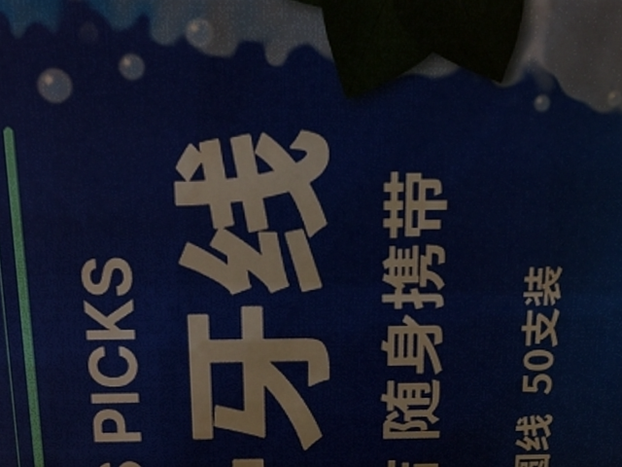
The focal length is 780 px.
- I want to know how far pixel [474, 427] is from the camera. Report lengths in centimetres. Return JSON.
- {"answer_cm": 6.0}
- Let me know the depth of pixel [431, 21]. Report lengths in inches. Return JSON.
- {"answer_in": 2.1}
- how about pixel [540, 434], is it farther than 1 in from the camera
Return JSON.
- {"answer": true}
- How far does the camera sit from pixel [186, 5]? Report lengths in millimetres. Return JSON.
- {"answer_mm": 53}
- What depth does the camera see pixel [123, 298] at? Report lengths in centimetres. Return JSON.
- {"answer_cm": 5.7}
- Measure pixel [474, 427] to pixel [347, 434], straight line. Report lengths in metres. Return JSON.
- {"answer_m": 0.010}
